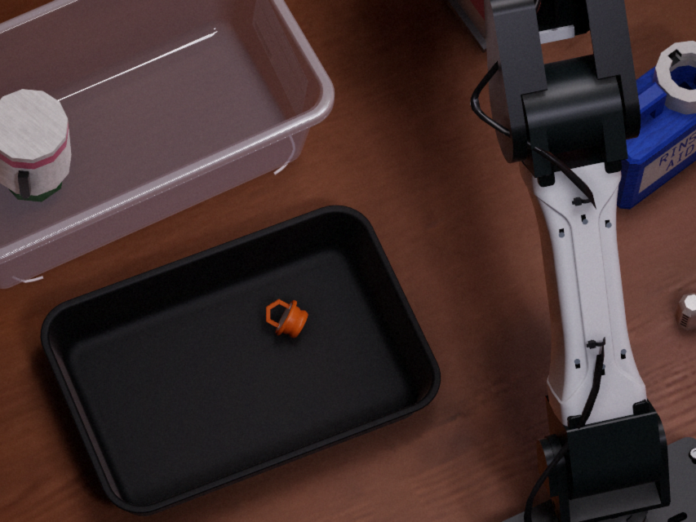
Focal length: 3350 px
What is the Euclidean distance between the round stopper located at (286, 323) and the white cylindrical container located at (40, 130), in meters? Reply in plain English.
Around 0.24 metres, point to point.

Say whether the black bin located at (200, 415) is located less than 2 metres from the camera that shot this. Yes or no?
no

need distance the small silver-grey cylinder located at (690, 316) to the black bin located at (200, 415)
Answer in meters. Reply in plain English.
It comes to 0.38 metres.

